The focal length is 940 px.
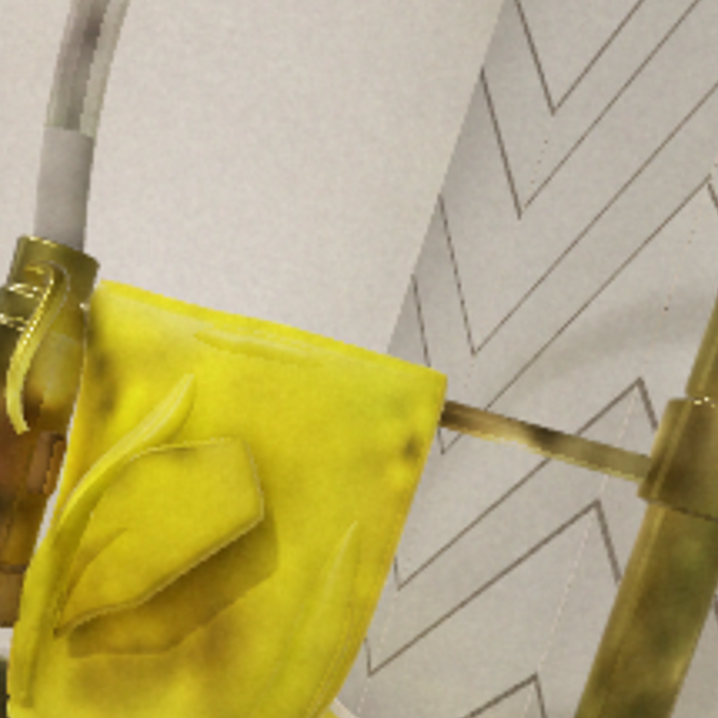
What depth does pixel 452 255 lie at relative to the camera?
0.663 m

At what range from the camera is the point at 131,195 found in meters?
0.611

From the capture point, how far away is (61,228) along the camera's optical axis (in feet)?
0.931

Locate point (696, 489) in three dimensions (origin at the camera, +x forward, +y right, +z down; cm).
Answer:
(25.8, 8.9, 3.6)

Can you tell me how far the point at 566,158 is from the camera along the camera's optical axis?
22.77 inches

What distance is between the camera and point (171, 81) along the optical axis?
617 millimetres

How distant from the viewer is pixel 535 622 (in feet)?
1.502

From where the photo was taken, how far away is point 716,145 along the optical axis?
470 millimetres

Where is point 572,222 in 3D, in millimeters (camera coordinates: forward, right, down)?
(551, 115, -71)

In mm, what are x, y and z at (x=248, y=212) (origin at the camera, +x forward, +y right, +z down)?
(648, -75, -93)

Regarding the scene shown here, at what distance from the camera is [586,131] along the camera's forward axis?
0.569m

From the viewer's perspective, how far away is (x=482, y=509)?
53.1 centimetres
